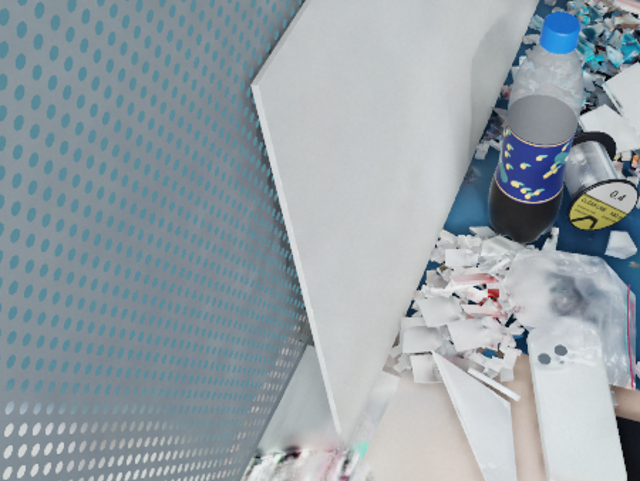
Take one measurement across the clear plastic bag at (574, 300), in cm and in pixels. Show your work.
Actual size ≈ 12.7 cm
Edge pixels: (513, 261), (635, 340)
Size in pixels = √((635 − 513)² + (340 − 261)²) = 145 px
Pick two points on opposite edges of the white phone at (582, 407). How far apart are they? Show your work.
Actual size ≈ 6.4 cm
Edge pixels: (537, 414), (612, 403)
Size in pixels = √((612 − 537)² + (414 − 403)²) = 76 px
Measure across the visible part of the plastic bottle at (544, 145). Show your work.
Actual size ≈ 5.7 cm
Edge pixels: (503, 137), (570, 151)
Size in pixels = √((570 − 503)² + (151 − 137)²) = 68 px
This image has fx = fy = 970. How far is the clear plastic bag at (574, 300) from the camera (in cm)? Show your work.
Distance = focal length × actual size ÷ size in pixels = 970 × 12.7 ÷ 145 = 85.0 cm
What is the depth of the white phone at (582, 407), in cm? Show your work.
Distance = focal length × actual size ÷ size in pixels = 970 × 6.4 ÷ 76 = 81.7 cm
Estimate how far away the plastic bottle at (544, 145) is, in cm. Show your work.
Distance = focal length × actual size ÷ size in pixels = 970 × 5.7 ÷ 68 = 81.3 cm
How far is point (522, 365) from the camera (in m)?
0.831
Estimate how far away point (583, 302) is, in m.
0.846
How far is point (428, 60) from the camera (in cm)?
78.4
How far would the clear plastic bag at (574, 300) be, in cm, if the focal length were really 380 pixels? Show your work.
Distance = focal length × actual size ÷ size in pixels = 380 × 12.7 ÷ 145 = 33.3 cm
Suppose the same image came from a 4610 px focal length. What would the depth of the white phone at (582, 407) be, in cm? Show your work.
Distance = focal length × actual size ÷ size in pixels = 4610 × 6.4 ÷ 76 = 388.2 cm
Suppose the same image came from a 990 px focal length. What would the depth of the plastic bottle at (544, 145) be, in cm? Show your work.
Distance = focal length × actual size ÷ size in pixels = 990 × 5.7 ÷ 68 = 83.0 cm
